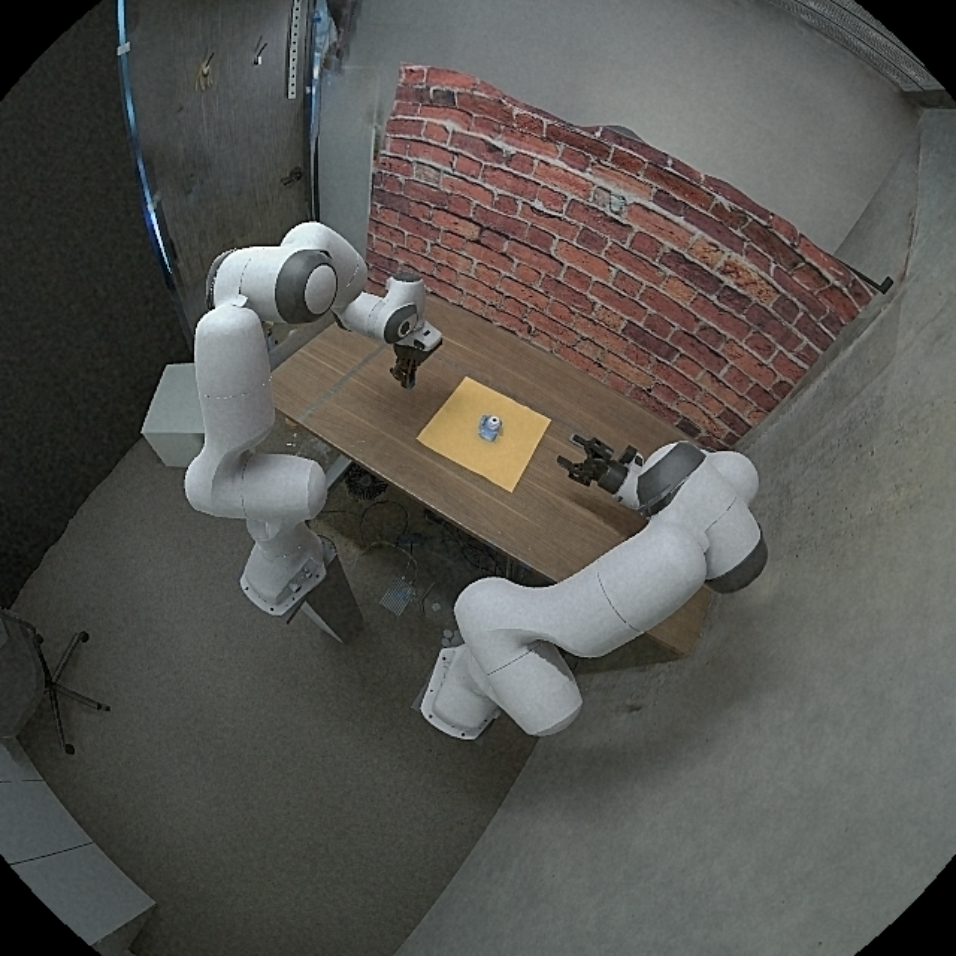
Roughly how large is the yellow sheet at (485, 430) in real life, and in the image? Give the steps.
Physical size ≈ 29.8 cm
Opposite edges: (442, 407), (531, 456)
Apparent size = √((531 - 442)² + (456 - 407)²) = 102 px
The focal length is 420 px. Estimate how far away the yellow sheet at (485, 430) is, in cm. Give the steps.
Distance from the camera = focal length × physical size / apparent size = 420 × 29.8 / 102 = 122.7 cm
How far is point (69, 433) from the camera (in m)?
1.351
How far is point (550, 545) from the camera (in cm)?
105.8
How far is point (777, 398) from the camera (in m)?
1.067
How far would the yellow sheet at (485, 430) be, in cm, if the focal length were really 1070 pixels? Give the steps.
Distance from the camera = focal length × physical size / apparent size = 1070 × 29.8 / 102 = 312.6 cm
